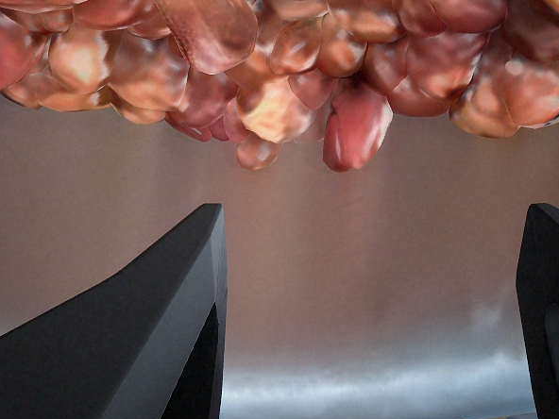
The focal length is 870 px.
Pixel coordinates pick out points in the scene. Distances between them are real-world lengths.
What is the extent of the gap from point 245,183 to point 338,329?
63 mm

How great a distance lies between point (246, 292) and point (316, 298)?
21 millimetres

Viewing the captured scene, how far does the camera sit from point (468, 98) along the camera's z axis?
0.883 feet

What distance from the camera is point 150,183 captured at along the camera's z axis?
28.7 cm

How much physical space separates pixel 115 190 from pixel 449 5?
119 millimetres

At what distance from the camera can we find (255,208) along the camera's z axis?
0.929 ft

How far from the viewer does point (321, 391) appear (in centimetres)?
24.9

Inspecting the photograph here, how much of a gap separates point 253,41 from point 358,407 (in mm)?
107

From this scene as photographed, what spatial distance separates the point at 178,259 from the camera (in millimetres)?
92

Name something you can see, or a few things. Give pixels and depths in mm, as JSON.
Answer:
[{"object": "dark pink meat chunk", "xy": [197, 25], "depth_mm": 232}]

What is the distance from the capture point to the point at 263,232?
277mm

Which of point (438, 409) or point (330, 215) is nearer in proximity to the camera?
point (438, 409)

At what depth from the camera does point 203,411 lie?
0.105m

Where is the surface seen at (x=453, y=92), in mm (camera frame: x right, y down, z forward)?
(54, -36, 269)

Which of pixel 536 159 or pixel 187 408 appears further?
pixel 536 159

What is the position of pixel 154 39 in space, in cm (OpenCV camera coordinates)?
(-3.8, -5.1, 26.3)

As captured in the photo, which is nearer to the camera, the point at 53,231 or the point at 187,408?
the point at 187,408

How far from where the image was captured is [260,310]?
0.854ft
